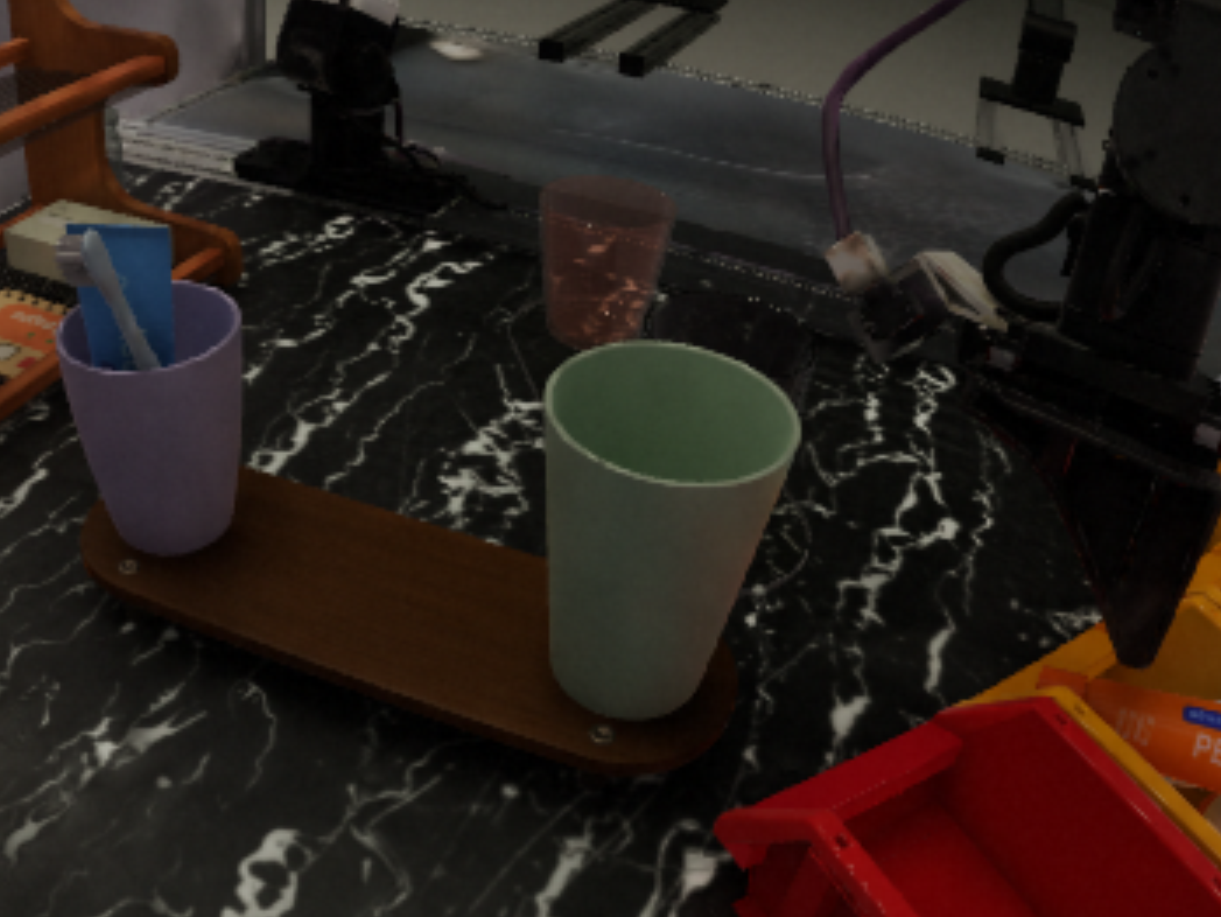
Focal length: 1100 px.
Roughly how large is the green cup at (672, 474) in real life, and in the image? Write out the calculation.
True size: about 13.9 cm
Edges: (669, 343), (679, 706)
Apparent size = sqrt((679 - 669)^2 + (706 - 343)^2) = 363 px
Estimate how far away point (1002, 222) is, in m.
0.96
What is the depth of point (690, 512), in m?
0.34
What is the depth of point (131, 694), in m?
0.45
